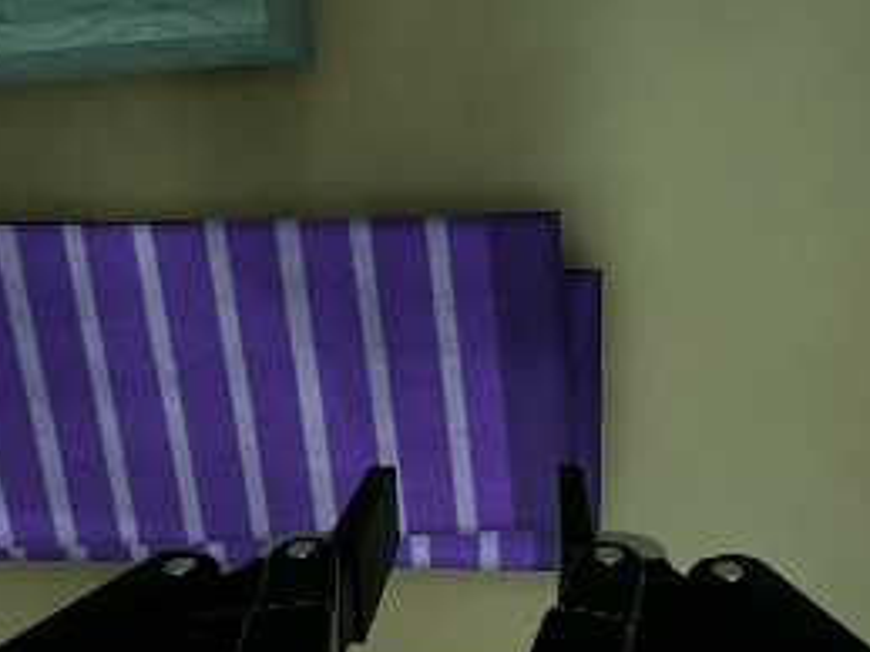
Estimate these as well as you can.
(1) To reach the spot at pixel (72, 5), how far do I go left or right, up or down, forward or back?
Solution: Left: 14.2 centimetres, then up: 12.8 centimetres, then forward: 10.6 centimetres.
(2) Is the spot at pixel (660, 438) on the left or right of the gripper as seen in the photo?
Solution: Right.
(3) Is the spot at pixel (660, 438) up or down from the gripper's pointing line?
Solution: Down.
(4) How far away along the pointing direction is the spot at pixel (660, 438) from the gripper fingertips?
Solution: Approx. 9.2 centimetres.
